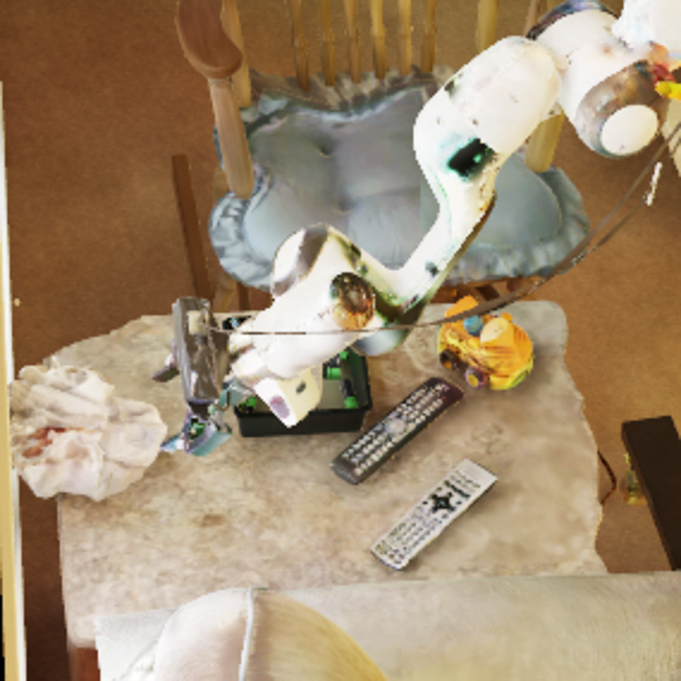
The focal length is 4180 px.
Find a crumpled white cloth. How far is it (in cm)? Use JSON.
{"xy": [82, 414], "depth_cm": 500.2}
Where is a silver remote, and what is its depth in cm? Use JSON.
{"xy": [450, 507], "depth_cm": 502.7}
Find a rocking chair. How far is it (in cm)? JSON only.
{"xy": [213, 48], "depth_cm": 538.1}
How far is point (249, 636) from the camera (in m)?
4.51
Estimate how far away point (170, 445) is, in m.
4.97
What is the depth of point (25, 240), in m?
6.15
